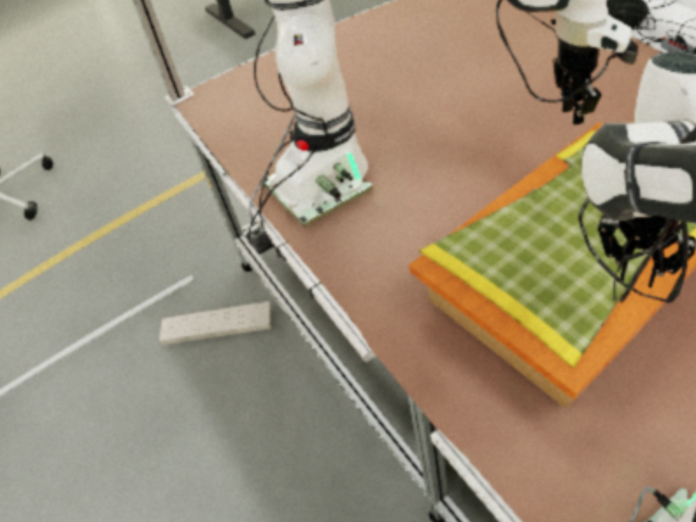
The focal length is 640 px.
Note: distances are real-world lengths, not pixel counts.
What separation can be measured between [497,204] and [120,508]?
142.9 cm

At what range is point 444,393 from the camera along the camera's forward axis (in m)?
1.014

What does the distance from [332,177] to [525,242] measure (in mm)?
454

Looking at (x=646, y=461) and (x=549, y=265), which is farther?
(x=549, y=265)

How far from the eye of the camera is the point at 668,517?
30.66 inches

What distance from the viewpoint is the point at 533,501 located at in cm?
86.3

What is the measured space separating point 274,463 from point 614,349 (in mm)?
1172

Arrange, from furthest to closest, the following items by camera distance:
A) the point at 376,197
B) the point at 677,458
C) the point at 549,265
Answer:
the point at 376,197
the point at 549,265
the point at 677,458

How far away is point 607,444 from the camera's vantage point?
0.900m

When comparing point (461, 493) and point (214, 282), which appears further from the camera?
point (214, 282)

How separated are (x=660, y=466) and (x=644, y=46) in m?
1.263

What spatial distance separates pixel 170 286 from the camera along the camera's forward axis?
2326 mm

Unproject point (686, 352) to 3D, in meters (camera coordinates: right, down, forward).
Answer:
(0.579, 0.151, 0.976)

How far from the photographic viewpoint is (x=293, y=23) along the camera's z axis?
3.626ft

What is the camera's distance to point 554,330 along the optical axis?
3.066 feet

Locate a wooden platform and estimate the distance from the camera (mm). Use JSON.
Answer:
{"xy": [446, 286], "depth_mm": 1032}

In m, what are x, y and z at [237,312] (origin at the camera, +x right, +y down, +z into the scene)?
(-0.377, 0.173, 2.144)

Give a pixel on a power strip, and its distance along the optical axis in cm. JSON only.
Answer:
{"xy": [205, 323], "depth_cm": 213.8}

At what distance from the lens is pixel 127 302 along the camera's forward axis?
231.4 centimetres
